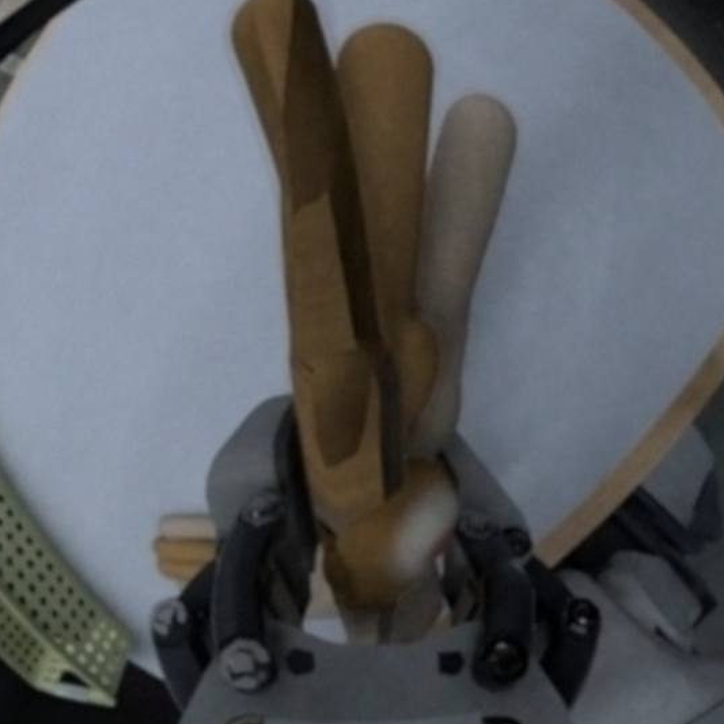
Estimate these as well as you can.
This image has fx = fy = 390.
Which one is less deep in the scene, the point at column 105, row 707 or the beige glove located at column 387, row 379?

Closer: the beige glove located at column 387, row 379

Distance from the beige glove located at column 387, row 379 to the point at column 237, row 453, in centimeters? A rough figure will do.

Looks like 4 centimeters.

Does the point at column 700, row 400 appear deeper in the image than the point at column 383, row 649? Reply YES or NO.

YES.

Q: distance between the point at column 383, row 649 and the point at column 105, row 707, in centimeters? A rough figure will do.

Straight line: 115 centimeters.

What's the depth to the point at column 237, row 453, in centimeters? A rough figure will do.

It's 8 centimeters away.

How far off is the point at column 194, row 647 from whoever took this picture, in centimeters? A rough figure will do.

Its depth is about 6 centimeters.

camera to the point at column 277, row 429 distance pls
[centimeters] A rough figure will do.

Estimated at 9 centimeters.

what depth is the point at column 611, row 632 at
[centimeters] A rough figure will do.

It's 19 centimeters away.

